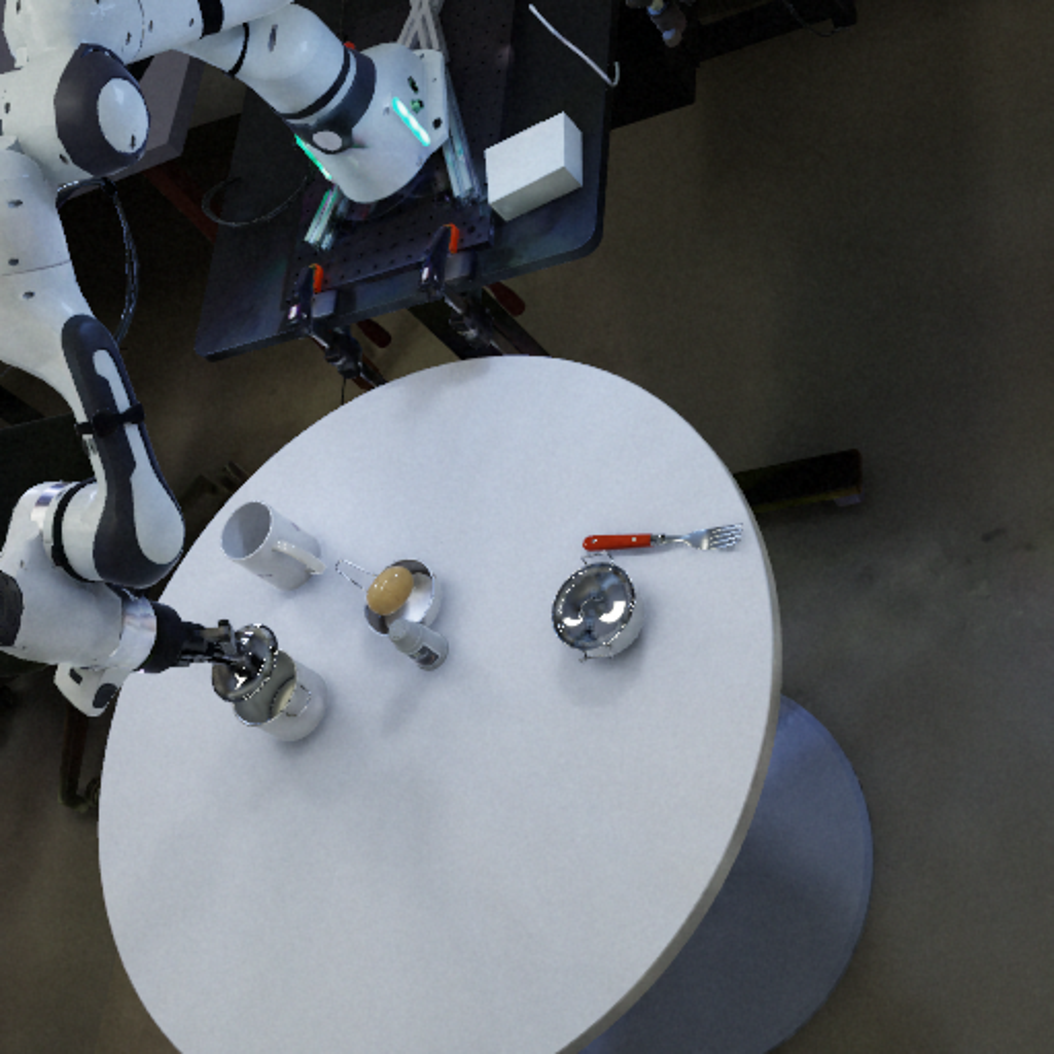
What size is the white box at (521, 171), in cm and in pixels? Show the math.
Physical span ~ 12.4 cm
Opposite edges: (487, 188), (582, 144)
Span in pixels = sqrt((582 - 487)**2 + (188 - 144)**2) = 105 px
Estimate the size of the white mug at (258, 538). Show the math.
Physical span ~ 12.5 cm
Opposite edges: (228, 517), (312, 576)
Span in pixels = sqrt((312 - 228)**2 + (576 - 517)**2) = 103 px
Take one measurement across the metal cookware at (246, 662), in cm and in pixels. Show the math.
Physical span ~ 9.3 cm
Opposite edges: (221, 697), (271, 630)
Span in pixels = sqrt((271 - 221)**2 + (697 - 630)**2) = 84 px
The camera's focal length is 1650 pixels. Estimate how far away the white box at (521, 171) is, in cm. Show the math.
Distance = focal length * physical span / span in pixels = 1650 * 12.4 / 105 = 194.9 cm
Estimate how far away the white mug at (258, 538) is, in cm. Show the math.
Distance = focal length * physical span / span in pixels = 1650 * 12.5 / 103 = 200.2 cm
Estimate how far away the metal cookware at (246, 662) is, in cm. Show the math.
Distance = focal length * physical span / span in pixels = 1650 * 9.3 / 84 = 182.7 cm
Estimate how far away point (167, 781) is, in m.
2.03
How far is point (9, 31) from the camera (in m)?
1.58
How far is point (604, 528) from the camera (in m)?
1.85
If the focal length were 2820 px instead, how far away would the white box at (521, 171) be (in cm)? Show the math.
Distance = focal length * physical span / span in pixels = 2820 * 12.4 / 105 = 333.0 cm
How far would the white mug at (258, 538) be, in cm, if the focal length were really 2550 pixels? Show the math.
Distance = focal length * physical span / span in pixels = 2550 * 12.5 / 103 = 309.5 cm
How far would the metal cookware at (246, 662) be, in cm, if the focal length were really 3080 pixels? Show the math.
Distance = focal length * physical span / span in pixels = 3080 * 9.3 / 84 = 341.0 cm
